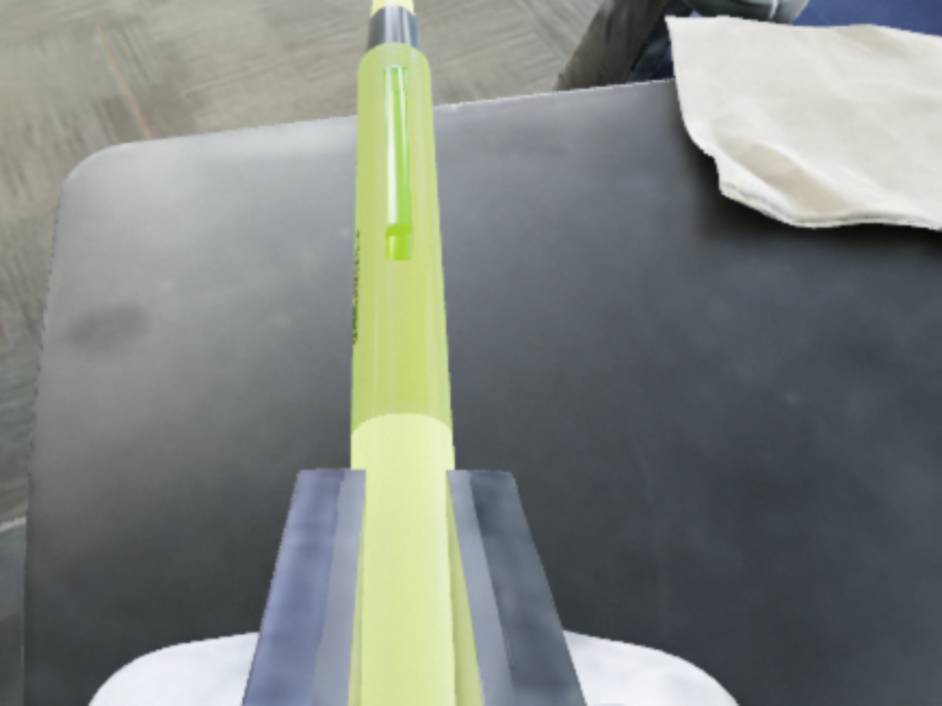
Query: How much do the fingers need to go left or right to get in line with the beige cloth near (849, 107)?
A: right: 17 centimeters
B: left: 17 centimeters
Result: A
Query: gripper cam: up or down to line up with the beige cloth near (849, 107)?
A: up
B: down
Result: A
Query: How far ahead, along the approach direction, is the beige cloth near (849, 107) from the gripper fingers?
A: 13 centimeters
B: 40 centimeters
C: 23 centimeters
Result: C
